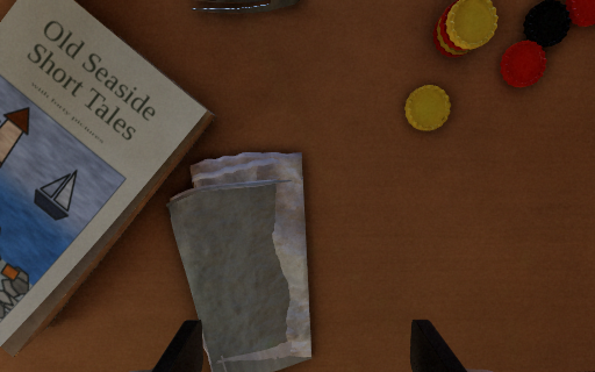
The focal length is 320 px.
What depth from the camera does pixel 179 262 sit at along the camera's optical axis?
0.773 feet

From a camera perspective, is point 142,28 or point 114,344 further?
point 114,344

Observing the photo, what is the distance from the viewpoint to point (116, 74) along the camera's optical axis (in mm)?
183

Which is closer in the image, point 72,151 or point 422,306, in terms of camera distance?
point 72,151

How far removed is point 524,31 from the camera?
0.235 meters

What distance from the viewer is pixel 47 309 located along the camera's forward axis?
0.202m

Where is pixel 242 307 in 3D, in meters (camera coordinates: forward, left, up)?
(0.233, 0.040, -0.088)

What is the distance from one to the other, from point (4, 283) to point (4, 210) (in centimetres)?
4.1

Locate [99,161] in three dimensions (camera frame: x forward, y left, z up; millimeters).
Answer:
(184, 114, 14)

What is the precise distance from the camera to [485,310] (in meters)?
0.264

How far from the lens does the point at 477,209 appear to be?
252 millimetres

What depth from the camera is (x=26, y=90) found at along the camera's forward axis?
18.5 centimetres

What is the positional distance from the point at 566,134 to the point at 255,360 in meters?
0.296

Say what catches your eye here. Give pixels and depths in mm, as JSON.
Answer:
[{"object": "silver utensil", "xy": [239, 11], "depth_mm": 213}, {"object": "black disc", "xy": [540, 18], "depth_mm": 232}, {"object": "folded white towel", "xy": [219, 234], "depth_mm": 225}, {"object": "yellow disc", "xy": [418, 112], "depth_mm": 233}, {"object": "red disc", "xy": [524, 68], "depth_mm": 236}]

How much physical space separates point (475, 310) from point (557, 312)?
73 millimetres

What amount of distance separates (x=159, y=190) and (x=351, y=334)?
0.184 meters

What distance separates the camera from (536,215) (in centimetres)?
25.7

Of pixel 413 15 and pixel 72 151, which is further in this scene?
pixel 413 15
